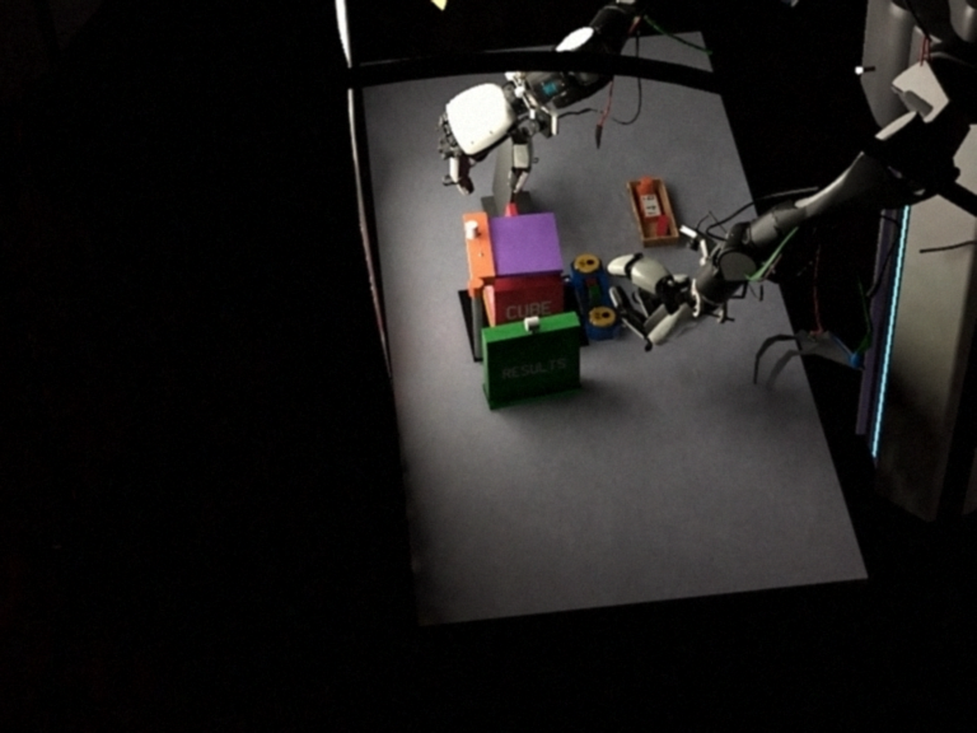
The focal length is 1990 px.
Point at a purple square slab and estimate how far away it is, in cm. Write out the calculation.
Position in the image: (514, 250)
Edges: (491, 248), (558, 242)
Span in the image = √((558 - 491)² + (248 - 242)²) = 67 px
True span ≈ 9.7 cm
Depth = focal length × true span / span in the image = 1990 × 9.7 / 67 = 288.1 cm
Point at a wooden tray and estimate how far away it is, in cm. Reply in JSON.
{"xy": [649, 229], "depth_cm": 308.1}
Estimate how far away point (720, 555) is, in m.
2.634
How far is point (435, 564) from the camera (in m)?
2.639
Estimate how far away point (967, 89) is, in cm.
261.3
